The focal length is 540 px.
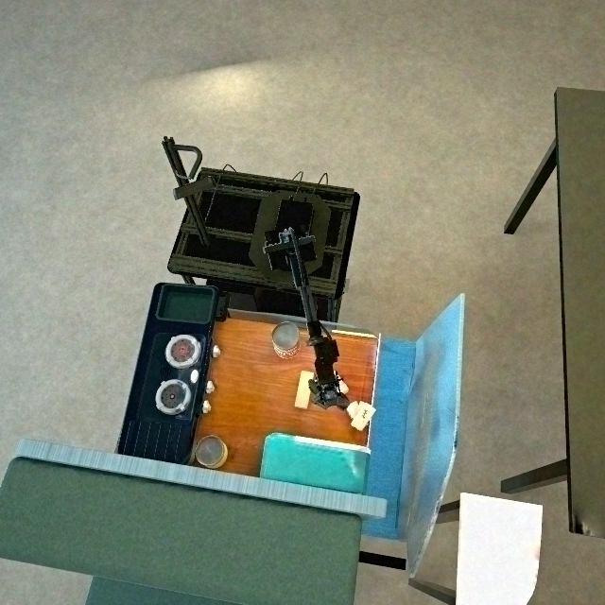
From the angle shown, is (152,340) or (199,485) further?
(152,340)

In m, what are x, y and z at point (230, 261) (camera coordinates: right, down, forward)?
(-0.204, -0.116, 1.512)

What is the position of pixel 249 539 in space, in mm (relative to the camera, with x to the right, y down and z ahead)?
(-91, 402, 912)

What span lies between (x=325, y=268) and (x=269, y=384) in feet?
1.206

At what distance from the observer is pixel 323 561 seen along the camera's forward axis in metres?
0.894

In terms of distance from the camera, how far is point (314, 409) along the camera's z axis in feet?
4.264

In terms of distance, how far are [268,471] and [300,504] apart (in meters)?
0.168

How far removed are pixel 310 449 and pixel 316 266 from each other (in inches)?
20.30

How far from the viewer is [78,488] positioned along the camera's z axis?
3.131 ft

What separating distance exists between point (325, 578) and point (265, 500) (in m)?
0.160

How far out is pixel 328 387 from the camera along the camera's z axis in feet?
3.569

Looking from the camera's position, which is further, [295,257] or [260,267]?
[260,267]

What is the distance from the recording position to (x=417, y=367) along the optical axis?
1.564 metres

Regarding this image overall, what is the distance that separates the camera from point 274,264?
1.091 metres

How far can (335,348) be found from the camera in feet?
3.465

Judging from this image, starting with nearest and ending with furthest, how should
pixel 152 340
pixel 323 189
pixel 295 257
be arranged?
1. pixel 295 257
2. pixel 152 340
3. pixel 323 189

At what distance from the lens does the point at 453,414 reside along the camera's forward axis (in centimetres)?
118.8
